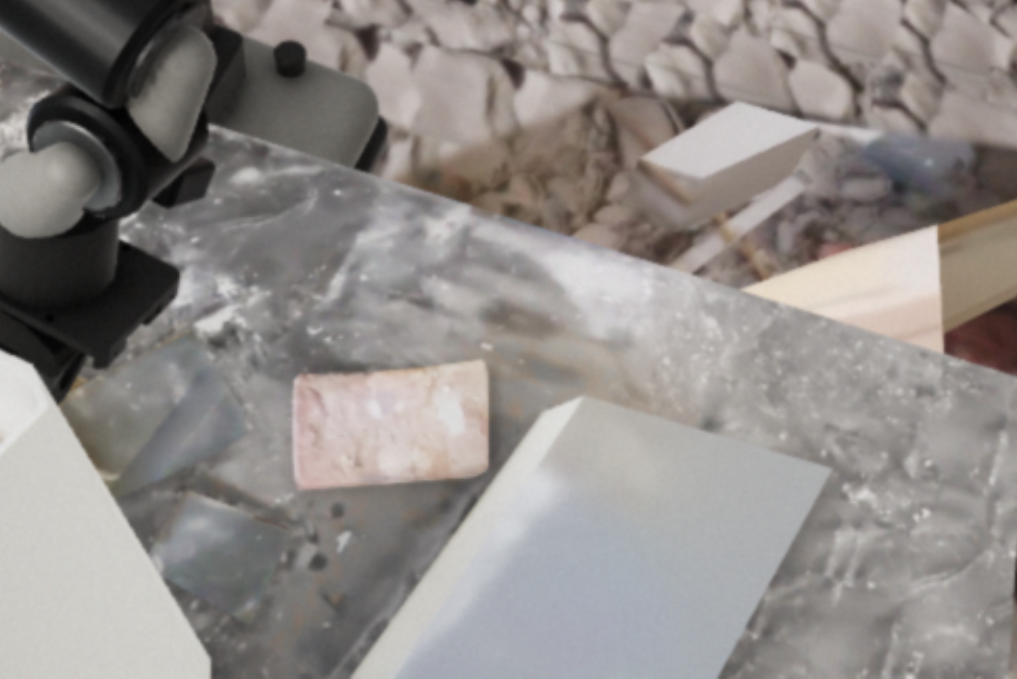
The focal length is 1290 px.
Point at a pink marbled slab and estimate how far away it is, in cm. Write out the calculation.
Pixel: (450, 410)
Edges: (292, 432), (488, 417)
Size in the image = √((488 - 292)² + (432 - 417)²) = 197 px
Actual size ≈ 10.9 cm
Distance = focal length · actual size / size in the image = 1290 · 10.9 / 197 = 71.4 cm
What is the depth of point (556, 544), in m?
0.667
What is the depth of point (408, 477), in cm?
71.2
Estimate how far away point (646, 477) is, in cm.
69.1
